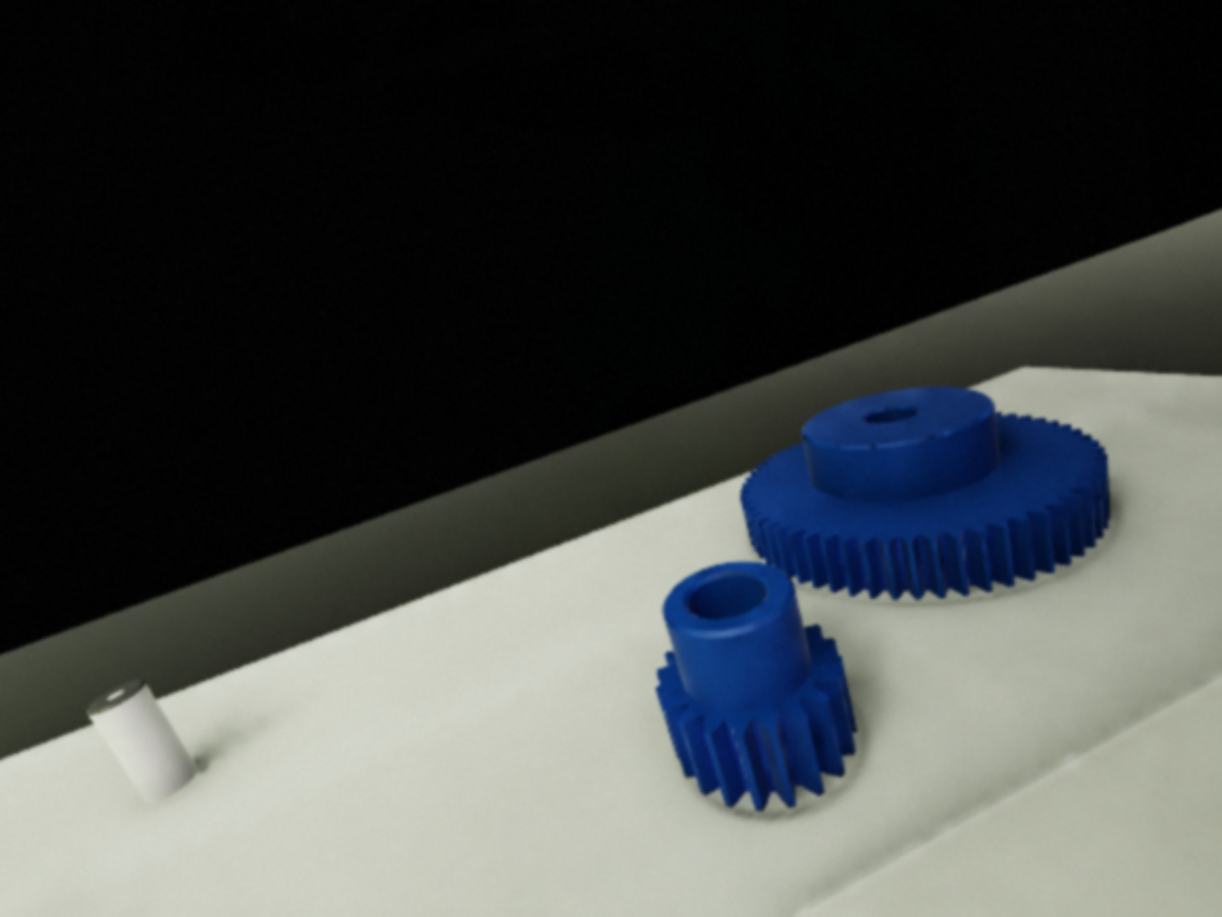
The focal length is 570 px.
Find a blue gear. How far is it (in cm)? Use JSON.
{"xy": [747, 661], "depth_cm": 6.0}
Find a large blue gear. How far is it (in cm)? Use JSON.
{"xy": [991, 482], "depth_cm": 9.5}
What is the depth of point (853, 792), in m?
0.06
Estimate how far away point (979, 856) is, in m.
0.04
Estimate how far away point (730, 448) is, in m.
0.20
